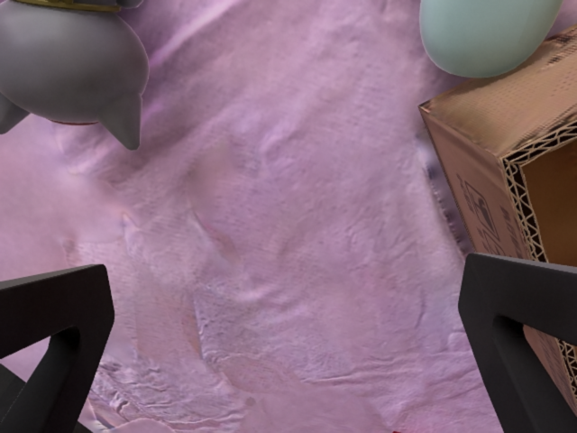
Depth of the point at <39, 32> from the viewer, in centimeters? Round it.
13
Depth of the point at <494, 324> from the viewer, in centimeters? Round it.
8
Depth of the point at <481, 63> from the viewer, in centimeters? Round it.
15
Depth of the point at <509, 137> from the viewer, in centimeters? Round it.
11
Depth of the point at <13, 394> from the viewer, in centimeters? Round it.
43
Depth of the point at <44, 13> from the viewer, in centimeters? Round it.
13
